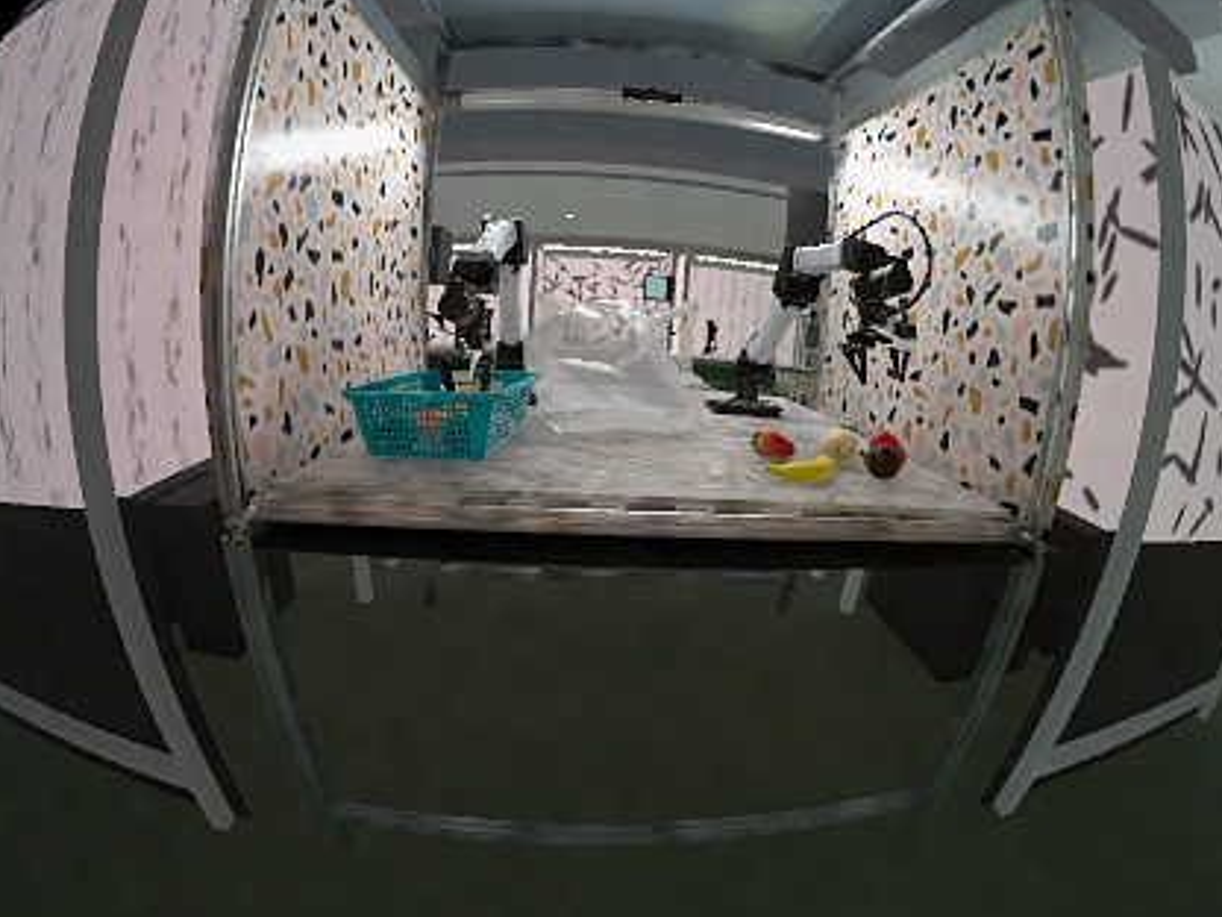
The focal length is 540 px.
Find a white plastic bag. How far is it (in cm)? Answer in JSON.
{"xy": [583, 365], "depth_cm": 100.1}
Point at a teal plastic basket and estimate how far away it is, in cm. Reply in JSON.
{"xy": [486, 442], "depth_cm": 75.6}
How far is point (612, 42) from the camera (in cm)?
124.0
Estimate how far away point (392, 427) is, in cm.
73.4
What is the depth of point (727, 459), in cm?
87.8
